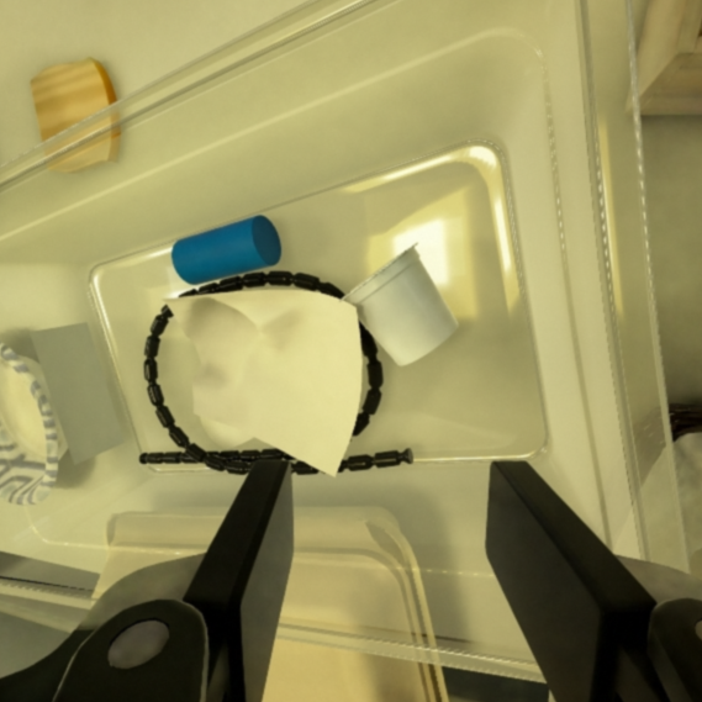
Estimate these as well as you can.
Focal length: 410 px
Distance (the paper towel @ x=288, y=358, the blue cylinder @ x=235, y=248): 70 mm
d(the surface at x=692, y=84, the white coffee pod @ x=405, y=313): 128 mm
depth of the white coffee pod @ x=405, y=313: 188 mm
